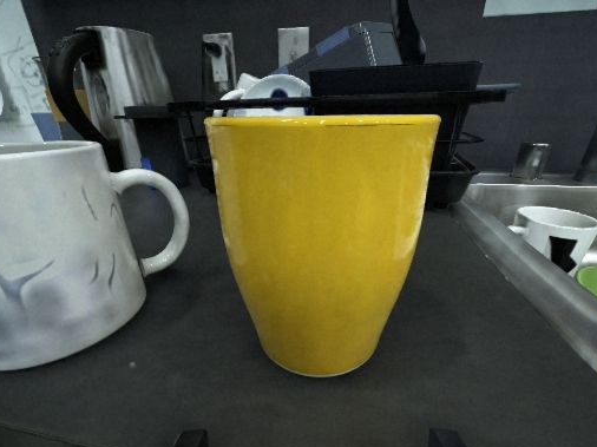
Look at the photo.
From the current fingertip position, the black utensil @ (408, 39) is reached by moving 9.6 cm right, 21.4 cm up and 22.7 cm forward.
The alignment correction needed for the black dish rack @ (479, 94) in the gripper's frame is 15.5 cm right and 15.6 cm up.
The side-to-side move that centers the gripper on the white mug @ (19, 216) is 11.7 cm left.
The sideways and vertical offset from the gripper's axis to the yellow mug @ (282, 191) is 1.0 cm left and 7.4 cm up.
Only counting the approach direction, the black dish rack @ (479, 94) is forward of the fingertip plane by 20.2 cm.
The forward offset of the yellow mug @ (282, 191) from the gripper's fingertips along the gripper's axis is 0.9 cm.
